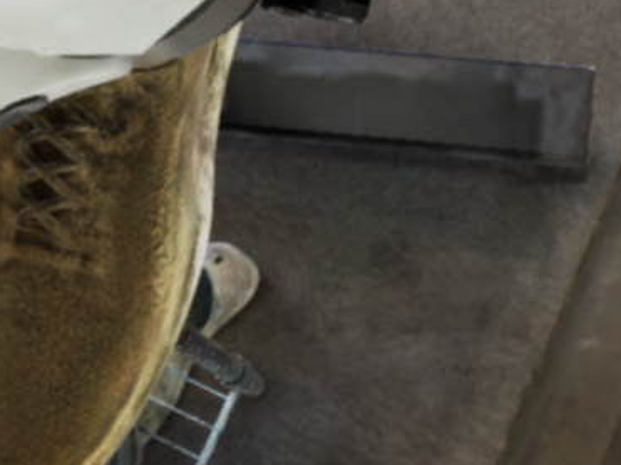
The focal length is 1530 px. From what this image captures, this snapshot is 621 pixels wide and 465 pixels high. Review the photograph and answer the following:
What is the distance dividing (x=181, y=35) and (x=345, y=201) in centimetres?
121.1

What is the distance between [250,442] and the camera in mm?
1543

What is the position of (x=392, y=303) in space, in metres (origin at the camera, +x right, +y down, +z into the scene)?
(0.083, 0.072, 1.553)

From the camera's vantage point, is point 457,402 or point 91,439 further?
point 457,402

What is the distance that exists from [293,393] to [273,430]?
0.042 m

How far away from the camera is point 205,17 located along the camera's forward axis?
368mm

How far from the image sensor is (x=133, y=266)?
561 millimetres

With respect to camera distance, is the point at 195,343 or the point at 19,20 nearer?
the point at 19,20

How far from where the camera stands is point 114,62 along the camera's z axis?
378 millimetres

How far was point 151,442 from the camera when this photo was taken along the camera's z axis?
5.103 feet

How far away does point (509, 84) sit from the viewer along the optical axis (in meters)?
1.398

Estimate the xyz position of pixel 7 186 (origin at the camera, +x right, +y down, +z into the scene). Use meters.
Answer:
(-0.109, -0.017, 0.552)

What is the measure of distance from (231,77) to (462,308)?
1.109ft

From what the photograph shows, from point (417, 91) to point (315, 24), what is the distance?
25.1cm

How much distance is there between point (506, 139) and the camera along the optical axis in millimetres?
1389

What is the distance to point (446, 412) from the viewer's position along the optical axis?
1.526m

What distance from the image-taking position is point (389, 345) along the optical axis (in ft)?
5.071

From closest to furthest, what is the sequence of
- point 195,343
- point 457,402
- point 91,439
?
point 91,439 < point 195,343 < point 457,402

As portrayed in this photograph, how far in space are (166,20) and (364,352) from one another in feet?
3.975

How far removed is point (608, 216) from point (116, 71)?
1221 millimetres

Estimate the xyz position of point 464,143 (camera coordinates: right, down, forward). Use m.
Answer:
(0.141, -0.082, 1.393)

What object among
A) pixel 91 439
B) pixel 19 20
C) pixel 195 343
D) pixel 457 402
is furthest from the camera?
pixel 457 402
